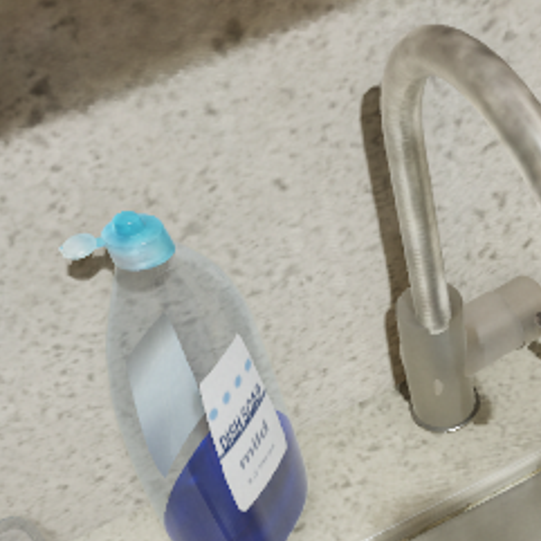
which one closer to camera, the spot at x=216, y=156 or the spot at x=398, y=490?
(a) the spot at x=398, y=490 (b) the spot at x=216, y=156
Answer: (b)
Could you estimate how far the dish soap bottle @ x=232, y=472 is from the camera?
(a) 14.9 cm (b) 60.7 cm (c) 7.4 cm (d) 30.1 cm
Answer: (b)
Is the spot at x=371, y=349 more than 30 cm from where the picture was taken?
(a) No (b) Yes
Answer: (b)
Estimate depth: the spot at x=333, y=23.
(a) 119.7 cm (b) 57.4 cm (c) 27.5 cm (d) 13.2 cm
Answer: (b)
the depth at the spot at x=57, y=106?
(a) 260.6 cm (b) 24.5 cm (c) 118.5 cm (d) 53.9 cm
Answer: (d)
